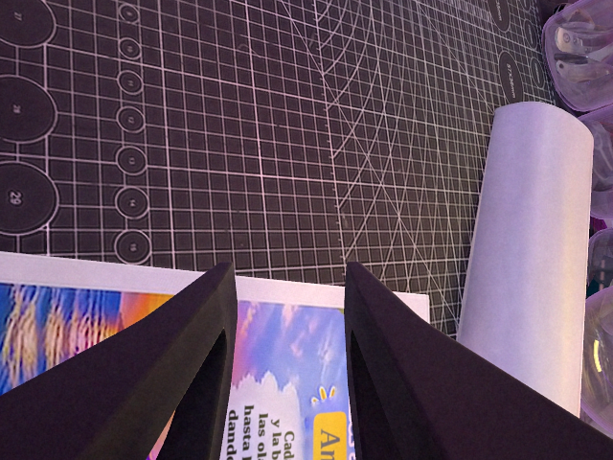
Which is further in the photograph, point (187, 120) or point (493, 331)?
point (493, 331)

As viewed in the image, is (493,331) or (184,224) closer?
(184,224)

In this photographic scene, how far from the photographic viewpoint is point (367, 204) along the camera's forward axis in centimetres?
28.5

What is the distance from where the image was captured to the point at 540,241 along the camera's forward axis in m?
0.31

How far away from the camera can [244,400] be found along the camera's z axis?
0.21m

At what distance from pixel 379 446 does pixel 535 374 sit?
23.4 centimetres

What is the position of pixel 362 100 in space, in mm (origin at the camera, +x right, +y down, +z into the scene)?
(36, -84, 299)

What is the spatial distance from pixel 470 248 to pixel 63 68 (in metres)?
0.28

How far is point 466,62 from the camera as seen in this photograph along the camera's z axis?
37.7 centimetres

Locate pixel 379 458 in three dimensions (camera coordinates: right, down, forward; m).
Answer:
(0.012, 0.039, 0.078)

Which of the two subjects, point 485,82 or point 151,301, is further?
point 485,82

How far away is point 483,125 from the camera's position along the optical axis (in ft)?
1.23

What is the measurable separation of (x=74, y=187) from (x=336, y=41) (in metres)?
0.19

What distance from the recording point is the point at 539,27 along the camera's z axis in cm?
46.3

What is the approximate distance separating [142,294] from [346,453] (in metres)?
0.13

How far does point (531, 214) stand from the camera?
0.32 metres

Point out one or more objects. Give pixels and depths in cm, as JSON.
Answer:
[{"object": "white paper roll", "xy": [548, 223], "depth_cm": 31.6}]

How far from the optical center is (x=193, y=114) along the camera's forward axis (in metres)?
0.23
